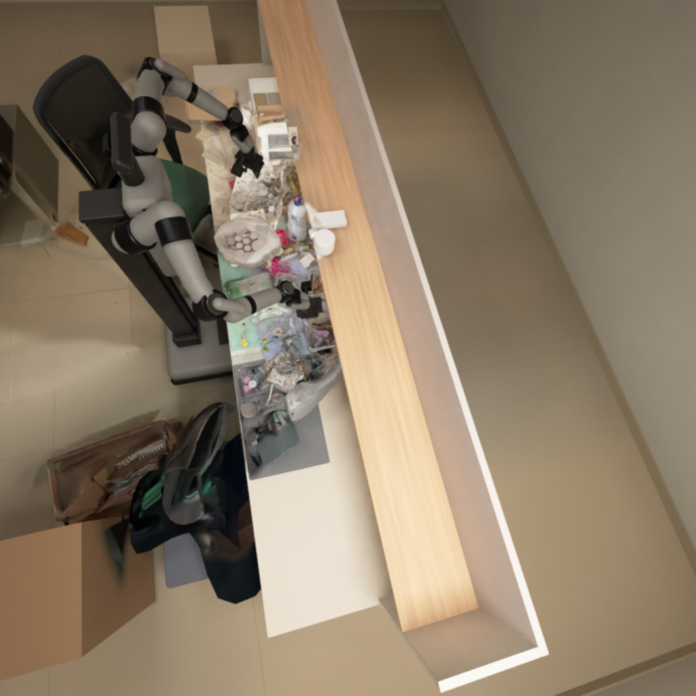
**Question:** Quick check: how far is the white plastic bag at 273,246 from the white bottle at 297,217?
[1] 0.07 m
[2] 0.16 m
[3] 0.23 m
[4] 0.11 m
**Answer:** 2

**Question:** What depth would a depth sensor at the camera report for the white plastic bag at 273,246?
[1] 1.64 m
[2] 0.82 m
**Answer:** 1

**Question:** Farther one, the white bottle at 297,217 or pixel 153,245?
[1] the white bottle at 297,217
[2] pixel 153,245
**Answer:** 1

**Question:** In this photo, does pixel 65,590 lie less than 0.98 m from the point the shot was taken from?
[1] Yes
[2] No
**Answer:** 2

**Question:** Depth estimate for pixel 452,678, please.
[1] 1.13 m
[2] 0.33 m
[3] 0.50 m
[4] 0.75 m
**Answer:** 4

